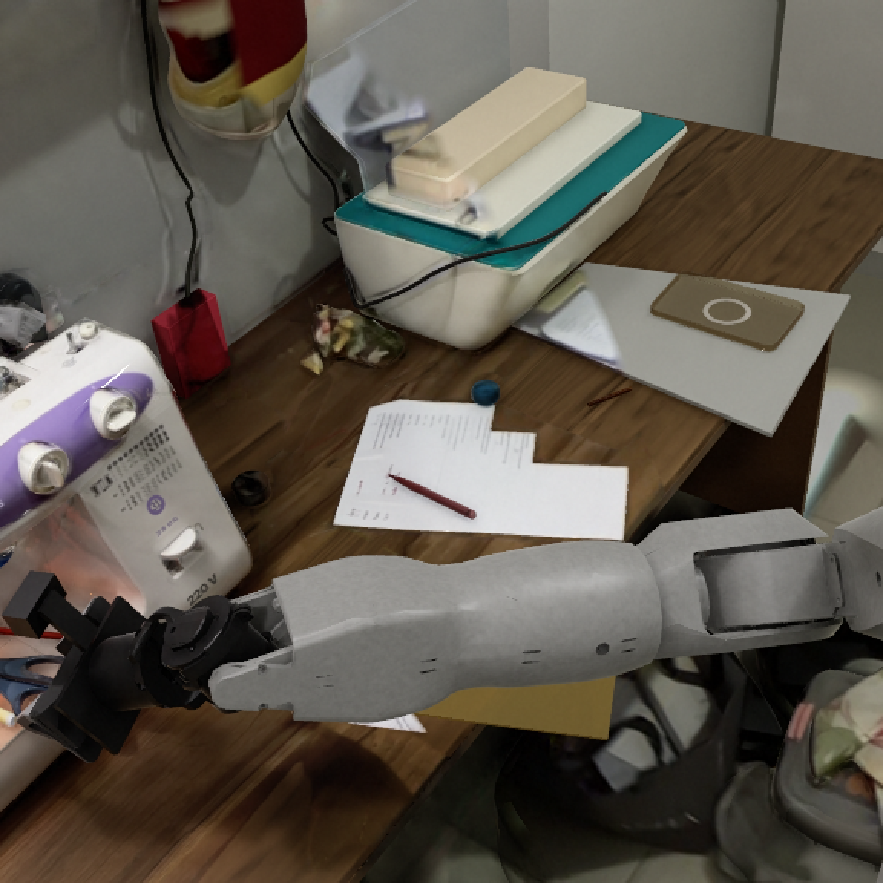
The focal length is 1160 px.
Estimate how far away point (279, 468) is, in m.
1.286
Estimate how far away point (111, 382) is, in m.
0.979
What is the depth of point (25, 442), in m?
0.924
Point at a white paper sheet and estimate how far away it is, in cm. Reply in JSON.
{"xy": [589, 494], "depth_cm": 119.9}
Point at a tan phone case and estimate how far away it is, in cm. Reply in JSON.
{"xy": [764, 330], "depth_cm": 136.9}
